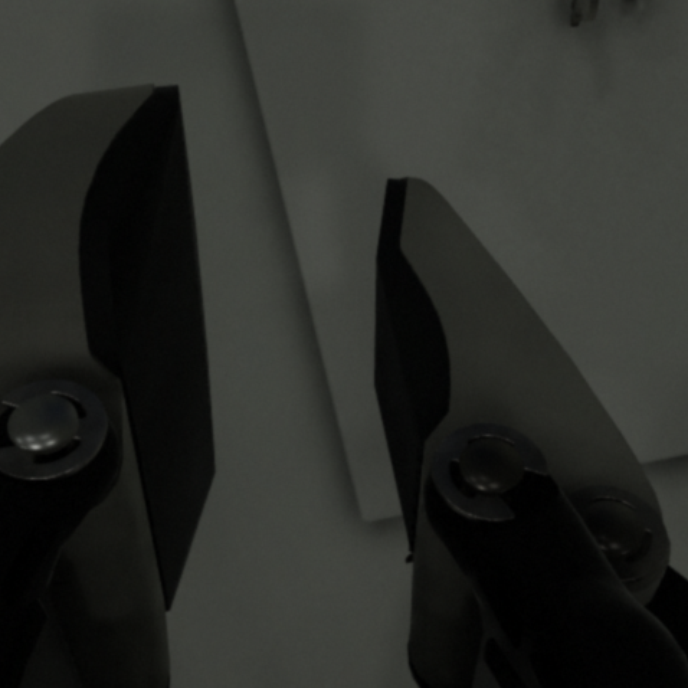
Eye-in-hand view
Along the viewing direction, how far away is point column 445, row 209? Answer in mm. 117
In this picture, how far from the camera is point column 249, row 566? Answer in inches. 11.5
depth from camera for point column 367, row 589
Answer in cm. 28.8
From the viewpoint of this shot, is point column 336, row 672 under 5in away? no
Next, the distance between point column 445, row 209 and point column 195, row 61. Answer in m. 0.184
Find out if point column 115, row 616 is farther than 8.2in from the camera no
